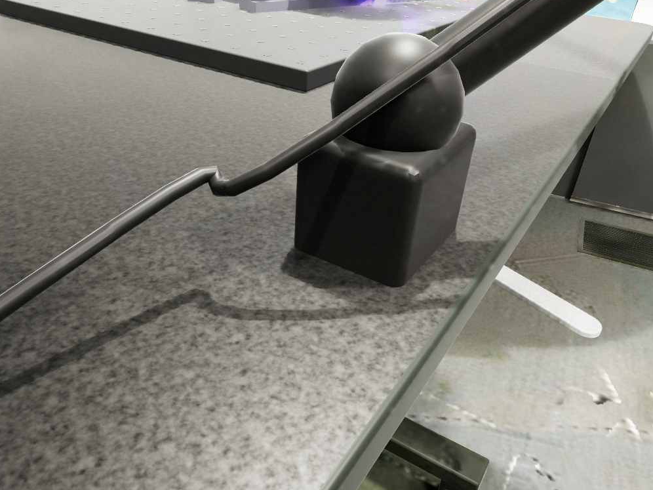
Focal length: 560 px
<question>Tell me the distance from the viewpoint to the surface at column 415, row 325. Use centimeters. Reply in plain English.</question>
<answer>The camera is 15.2 cm from the surface at column 415, row 325.</answer>
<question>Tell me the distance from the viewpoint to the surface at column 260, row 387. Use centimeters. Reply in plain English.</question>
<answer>The camera is 12.9 cm from the surface at column 260, row 387.</answer>
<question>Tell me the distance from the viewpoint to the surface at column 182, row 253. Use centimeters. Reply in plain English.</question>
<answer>The camera is 17.5 cm from the surface at column 182, row 253.</answer>
